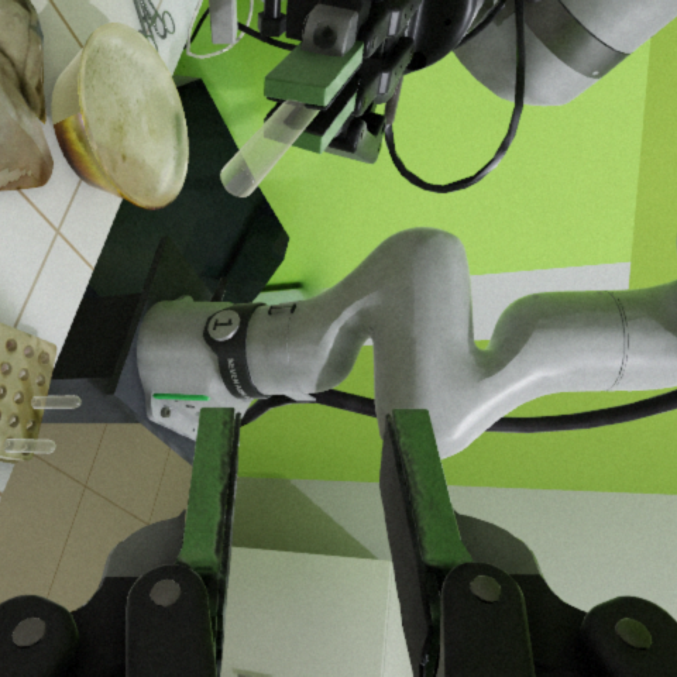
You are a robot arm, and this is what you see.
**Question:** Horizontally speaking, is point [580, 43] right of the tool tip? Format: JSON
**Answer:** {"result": true}

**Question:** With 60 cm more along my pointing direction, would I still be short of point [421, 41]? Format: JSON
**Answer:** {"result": false}

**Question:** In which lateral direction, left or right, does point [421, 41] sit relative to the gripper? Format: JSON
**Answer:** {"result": "right"}

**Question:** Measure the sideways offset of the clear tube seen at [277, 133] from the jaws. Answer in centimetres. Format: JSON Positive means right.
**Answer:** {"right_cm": -0.7}

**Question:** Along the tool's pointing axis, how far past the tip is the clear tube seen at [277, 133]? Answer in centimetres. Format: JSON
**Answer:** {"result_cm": 10.5}

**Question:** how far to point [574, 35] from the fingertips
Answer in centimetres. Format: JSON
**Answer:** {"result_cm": 35.6}

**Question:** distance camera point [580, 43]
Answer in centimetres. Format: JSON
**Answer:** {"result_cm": 38.1}

